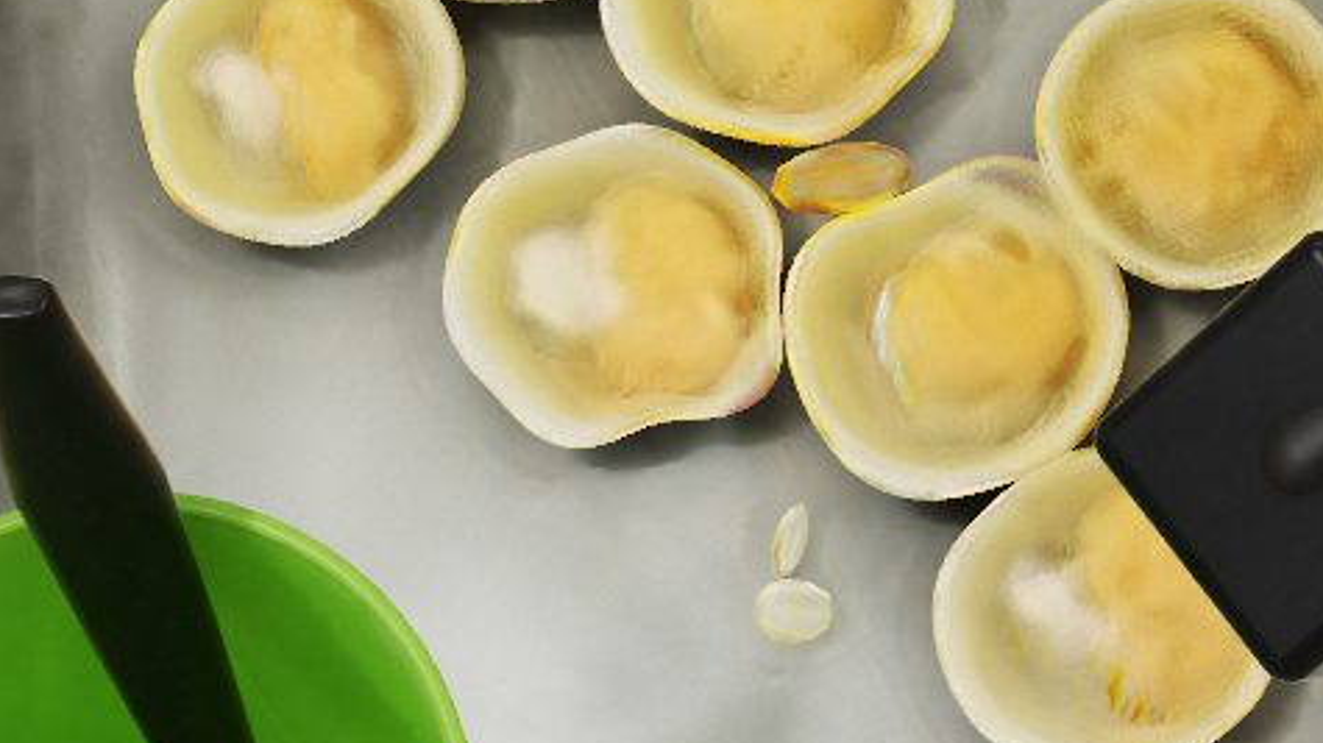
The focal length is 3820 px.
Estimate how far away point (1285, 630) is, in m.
0.467
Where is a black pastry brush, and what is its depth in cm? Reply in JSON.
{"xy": [129, 599], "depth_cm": 43.1}
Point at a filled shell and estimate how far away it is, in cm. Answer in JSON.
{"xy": [633, 301], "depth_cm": 59.8}
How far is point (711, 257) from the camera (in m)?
0.598
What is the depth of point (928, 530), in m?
0.602
